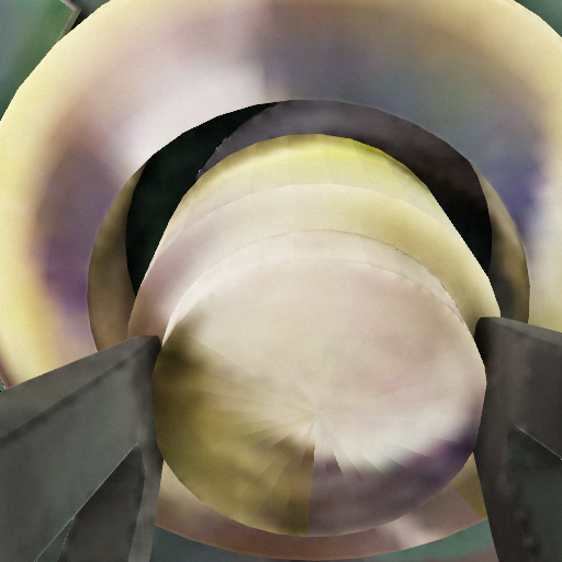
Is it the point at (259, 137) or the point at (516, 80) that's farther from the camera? point at (259, 137)
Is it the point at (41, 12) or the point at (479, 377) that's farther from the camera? point at (41, 12)
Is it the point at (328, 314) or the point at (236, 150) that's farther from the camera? point at (236, 150)
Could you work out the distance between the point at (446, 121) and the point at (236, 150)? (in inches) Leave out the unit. 1.4
